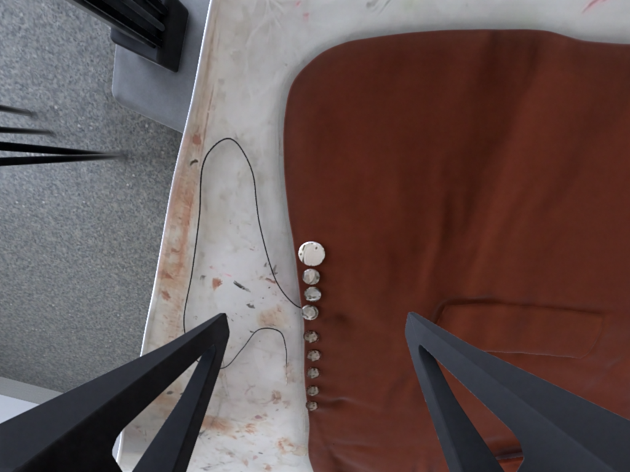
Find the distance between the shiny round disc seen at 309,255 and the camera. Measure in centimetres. 16.3
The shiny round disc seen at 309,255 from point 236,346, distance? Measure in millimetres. 123
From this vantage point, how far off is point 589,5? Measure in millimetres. 119
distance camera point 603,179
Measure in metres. 0.142
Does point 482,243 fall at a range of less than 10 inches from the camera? yes
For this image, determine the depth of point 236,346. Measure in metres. 0.211
